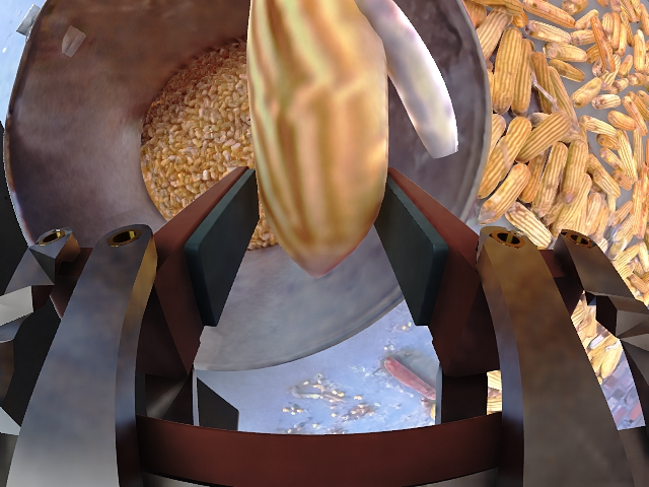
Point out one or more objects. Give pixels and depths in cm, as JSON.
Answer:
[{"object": "stripped cob", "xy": [418, 383], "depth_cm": 60.4}, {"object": "deeply furrowed ear", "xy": [316, 71], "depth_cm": 7.0}, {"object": "yellow ear", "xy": [548, 86], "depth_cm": 47.0}]

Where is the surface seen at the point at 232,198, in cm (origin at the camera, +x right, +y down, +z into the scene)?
(-2.3, -1.1, 7.3)

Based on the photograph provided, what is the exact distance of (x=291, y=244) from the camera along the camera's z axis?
0.300ft

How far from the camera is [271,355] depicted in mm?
169

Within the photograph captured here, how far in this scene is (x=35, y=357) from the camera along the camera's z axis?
13.8 centimetres

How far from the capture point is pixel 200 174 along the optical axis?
0.32 m

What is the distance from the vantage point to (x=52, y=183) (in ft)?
0.51

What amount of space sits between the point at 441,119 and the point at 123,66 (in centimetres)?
28.5

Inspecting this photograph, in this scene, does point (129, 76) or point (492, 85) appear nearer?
point (129, 76)

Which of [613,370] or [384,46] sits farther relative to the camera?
[613,370]

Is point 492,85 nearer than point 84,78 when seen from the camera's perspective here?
No

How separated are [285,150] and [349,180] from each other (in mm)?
19

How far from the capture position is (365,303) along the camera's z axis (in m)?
0.18

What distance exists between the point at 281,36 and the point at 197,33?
286 millimetres

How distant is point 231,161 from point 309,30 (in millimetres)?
284

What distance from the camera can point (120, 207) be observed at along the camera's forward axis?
24.9 cm

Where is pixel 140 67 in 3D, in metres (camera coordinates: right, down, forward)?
(-0.188, -0.180, 0.233)

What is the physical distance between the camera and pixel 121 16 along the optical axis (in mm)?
155
